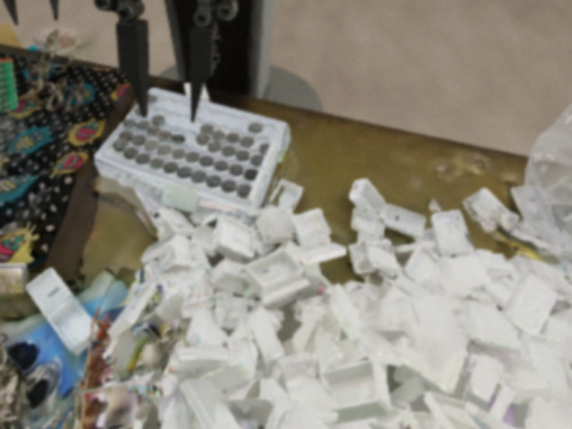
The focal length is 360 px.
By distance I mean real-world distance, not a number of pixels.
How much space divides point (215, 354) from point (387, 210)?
18.7 centimetres

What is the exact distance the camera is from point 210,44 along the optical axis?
185 mm

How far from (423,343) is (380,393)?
0.040m

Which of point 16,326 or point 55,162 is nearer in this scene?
point 16,326

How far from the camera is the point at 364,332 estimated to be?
0.624ft

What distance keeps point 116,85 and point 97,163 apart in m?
0.119

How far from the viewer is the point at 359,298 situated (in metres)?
0.223

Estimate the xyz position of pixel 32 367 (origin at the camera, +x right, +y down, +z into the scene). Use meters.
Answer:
(-0.143, 0.083, 0.193)

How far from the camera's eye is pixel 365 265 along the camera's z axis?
9.98 inches

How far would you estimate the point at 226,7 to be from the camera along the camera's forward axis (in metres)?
0.170

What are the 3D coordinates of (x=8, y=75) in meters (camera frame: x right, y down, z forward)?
(-0.278, -0.139, 0.297)

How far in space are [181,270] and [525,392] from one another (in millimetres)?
171

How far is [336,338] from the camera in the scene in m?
0.196

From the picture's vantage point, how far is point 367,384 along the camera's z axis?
0.176 metres

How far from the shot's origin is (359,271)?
0.249m
